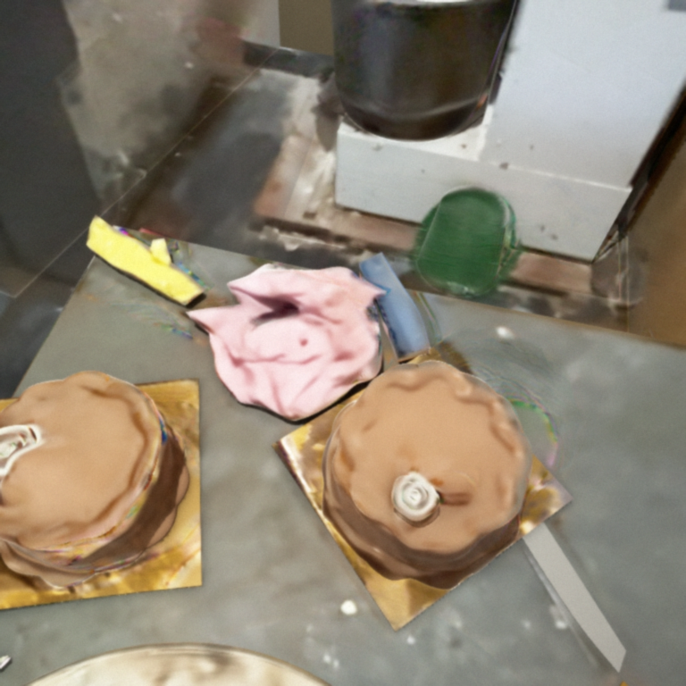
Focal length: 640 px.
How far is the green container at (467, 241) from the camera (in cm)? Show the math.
Real size ≈ 28.5 cm
Opposite edges: (453, 295), (472, 185)
Apparent size = sqrt((472 - 453)^2 + (295 - 185)^2) = 112 px
Distance from the camera = focal length * real size / apparent size = 640 * 28.5 / 112 = 162.9 cm
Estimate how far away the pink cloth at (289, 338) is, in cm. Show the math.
Real size ≈ 16.6 cm
Opposite edges: (217, 375), (386, 291)
Apparent size = sqrt((386 - 217)^2 + (375 - 291)^2) = 189 px
Distance from the camera = focal length * real size / apparent size = 640 * 16.6 / 189 = 56.2 cm
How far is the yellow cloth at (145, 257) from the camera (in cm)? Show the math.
Real size ≈ 4.2 cm
Opposite edges: (134, 278), (157, 239)
Apparent size = sqrt((157 - 134)^2 + (278 - 239)^2) = 45 px
Distance from the camera = focal length * real size / apparent size = 640 * 4.2 / 45 = 59.7 cm
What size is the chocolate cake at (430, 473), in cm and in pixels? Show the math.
Real size ≈ 16.2 cm
Opposite edges: (333, 538), (517, 416)
Apparent size = sqrt((517 - 333)^2 + (538 - 416)^2) = 221 px
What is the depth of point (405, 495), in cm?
41.6
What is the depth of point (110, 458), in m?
0.44
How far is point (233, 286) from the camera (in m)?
0.57
